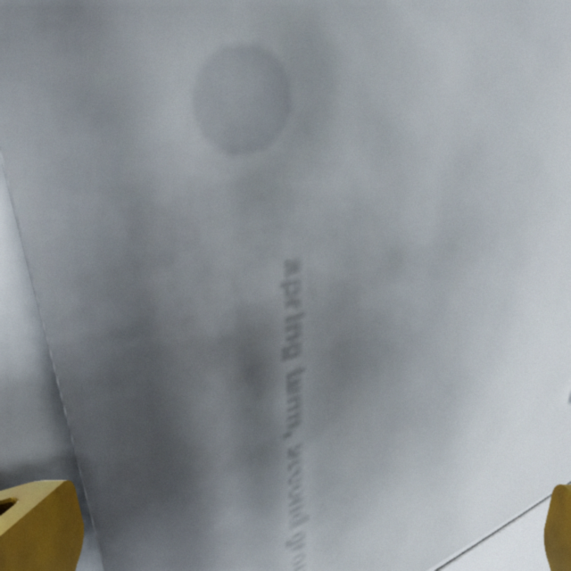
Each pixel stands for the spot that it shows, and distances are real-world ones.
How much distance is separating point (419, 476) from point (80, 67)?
0.136 m

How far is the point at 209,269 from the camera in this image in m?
0.102

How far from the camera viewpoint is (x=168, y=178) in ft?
0.300

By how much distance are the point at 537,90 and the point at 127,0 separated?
0.307ft

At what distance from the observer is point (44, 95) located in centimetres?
7.8

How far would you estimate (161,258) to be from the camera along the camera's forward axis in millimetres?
96

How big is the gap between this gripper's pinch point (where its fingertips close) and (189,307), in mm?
39

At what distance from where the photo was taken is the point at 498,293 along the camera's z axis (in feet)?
0.487

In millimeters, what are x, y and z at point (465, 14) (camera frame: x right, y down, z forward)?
(35, -53, 111)

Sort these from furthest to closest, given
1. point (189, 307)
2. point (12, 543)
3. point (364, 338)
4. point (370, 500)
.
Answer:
point (370, 500) → point (364, 338) → point (189, 307) → point (12, 543)

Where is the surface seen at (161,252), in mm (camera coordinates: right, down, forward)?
(-21, -6, 96)

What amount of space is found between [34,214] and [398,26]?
7.1 cm

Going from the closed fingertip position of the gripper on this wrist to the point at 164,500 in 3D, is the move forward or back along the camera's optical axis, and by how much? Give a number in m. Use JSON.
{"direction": "forward", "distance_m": 0.023}

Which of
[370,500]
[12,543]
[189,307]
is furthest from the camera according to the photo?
[370,500]

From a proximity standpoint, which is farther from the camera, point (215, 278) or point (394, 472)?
point (394, 472)

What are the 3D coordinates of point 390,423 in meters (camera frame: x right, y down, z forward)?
(0.027, 0.035, 0.146)

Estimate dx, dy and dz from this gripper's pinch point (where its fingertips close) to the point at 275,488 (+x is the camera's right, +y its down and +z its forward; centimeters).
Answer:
(-0.6, 1.1, 3.9)

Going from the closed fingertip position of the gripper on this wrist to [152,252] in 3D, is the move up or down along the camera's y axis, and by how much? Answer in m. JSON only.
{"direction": "up", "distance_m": 0.042}

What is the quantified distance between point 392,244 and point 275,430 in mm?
48

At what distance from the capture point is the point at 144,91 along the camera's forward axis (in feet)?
0.278

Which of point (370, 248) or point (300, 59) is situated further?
point (370, 248)

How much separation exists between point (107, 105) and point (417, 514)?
143 mm

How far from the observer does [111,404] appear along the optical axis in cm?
10.2

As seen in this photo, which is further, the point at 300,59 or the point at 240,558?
the point at 240,558

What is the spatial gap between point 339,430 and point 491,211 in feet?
0.208

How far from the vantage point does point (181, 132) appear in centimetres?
9.0

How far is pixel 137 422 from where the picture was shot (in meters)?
0.106
